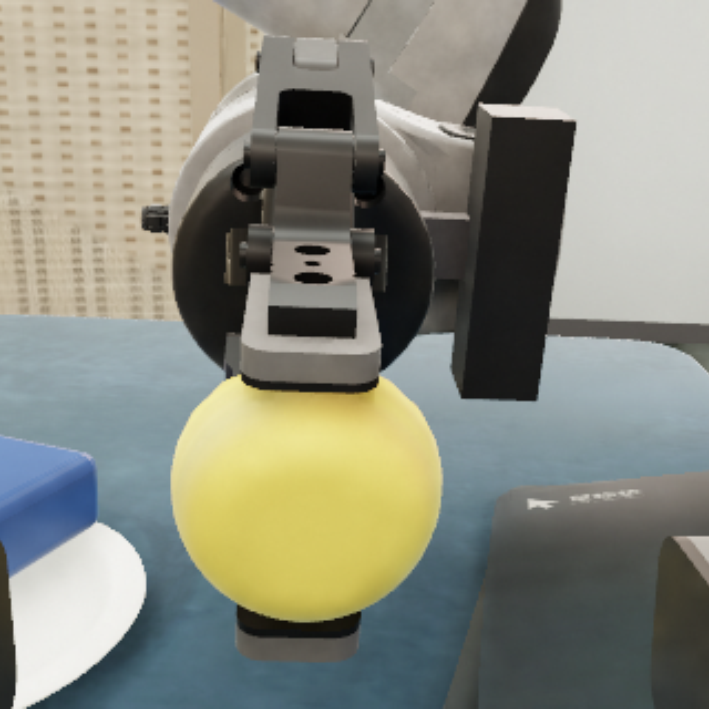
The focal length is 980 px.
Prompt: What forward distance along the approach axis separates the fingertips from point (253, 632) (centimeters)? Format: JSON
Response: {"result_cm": 5.2}

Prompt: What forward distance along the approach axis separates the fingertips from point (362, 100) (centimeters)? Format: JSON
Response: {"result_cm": 10.4}

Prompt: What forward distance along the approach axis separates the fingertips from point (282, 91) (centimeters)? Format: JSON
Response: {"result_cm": 10.6}

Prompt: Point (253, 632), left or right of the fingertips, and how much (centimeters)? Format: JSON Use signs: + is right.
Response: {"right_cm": -1.5}

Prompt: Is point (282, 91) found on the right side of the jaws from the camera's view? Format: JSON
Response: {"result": false}

